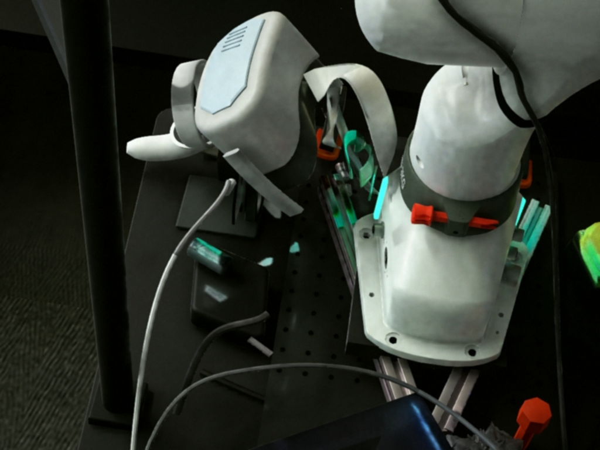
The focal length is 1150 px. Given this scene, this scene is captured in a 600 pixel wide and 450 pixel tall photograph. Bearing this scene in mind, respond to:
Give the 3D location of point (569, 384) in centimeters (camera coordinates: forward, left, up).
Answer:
(120.7, -28.3, -16.7)

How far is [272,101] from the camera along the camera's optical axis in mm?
1102

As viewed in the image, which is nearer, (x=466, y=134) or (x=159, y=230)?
(x=466, y=134)

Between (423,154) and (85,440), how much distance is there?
1.406 ft

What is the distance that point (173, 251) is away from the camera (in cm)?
127.1

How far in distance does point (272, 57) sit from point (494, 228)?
271mm

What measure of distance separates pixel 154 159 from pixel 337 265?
0.803 feet

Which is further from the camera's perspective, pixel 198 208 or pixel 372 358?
pixel 198 208

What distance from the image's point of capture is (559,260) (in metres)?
1.308

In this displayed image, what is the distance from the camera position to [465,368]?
1.155 metres

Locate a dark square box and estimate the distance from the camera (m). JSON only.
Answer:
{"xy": [222, 297], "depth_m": 1.200}

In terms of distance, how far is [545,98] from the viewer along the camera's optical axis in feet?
3.209

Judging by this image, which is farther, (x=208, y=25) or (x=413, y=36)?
(x=208, y=25)

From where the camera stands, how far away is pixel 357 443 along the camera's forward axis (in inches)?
40.26

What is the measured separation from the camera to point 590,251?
4.081 ft

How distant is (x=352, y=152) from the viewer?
128.3cm

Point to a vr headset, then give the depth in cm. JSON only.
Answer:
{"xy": [274, 86], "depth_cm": 110.9}

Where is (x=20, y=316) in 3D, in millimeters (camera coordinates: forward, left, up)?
(2108, 512, -167)

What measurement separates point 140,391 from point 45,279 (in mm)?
1138
